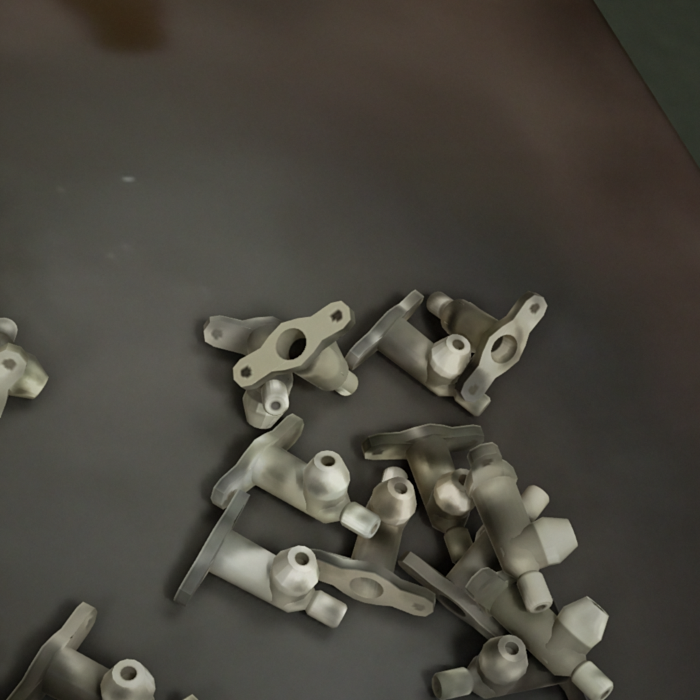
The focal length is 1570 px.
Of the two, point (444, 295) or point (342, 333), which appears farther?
point (444, 295)

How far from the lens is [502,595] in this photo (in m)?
0.519

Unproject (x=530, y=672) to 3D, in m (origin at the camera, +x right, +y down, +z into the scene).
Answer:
(0.060, 0.106, 0.517)

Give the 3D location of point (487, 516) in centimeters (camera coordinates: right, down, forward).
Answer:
(4.6, 5.6, 52.4)

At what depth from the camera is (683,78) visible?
2135mm

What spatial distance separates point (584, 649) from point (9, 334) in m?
0.223

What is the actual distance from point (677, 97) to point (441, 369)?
161.3cm

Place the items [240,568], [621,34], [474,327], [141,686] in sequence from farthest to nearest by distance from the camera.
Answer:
[621,34], [474,327], [240,568], [141,686]

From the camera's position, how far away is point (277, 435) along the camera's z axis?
547mm

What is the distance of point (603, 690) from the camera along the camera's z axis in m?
0.500

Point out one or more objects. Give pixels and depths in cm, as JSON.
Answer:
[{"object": "pipe fitting", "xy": [496, 508], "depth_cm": 52.2}]

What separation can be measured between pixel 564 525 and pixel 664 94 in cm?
167.0

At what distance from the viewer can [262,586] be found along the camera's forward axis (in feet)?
1.681

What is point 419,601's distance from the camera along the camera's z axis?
52.5 cm

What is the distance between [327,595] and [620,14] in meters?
1.798

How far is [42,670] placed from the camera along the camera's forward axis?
0.468 m

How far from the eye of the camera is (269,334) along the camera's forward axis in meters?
0.568

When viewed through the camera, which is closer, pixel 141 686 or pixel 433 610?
pixel 141 686
